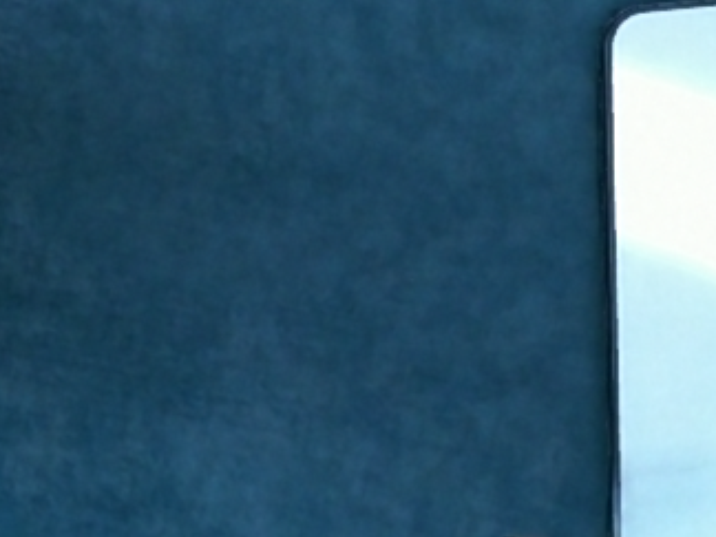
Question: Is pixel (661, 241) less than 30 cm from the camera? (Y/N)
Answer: N

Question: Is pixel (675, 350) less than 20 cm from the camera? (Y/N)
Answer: N

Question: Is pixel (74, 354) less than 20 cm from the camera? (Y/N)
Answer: N

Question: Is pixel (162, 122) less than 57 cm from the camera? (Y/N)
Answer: Y

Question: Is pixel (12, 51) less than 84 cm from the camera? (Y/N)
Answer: Y

